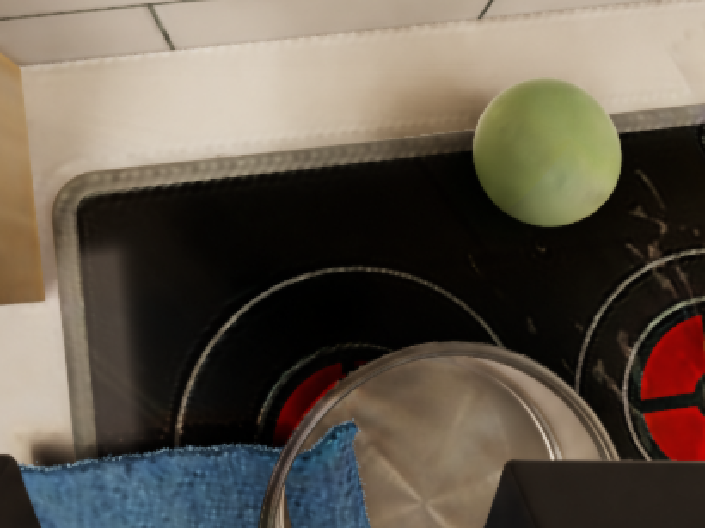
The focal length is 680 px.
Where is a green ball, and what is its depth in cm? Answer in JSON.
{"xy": [520, 143], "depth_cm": 17.7}
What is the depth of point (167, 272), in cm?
20.6
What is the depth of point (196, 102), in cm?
21.4
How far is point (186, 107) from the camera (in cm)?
21.4
